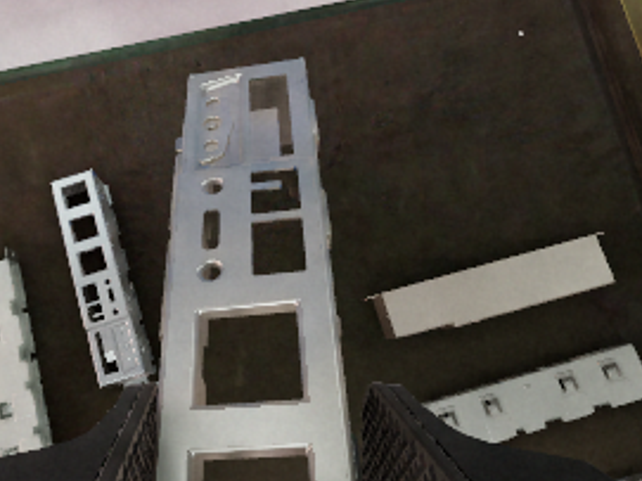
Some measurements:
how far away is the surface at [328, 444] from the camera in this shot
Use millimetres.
About 73 mm.
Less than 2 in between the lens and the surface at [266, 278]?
No
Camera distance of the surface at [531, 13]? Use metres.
Maybe 0.411 m.
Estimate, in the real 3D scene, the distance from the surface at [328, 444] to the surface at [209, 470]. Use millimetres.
Around 275 mm.
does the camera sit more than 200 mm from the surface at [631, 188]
Yes
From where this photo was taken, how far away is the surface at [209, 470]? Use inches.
It's about 12.6 in away.
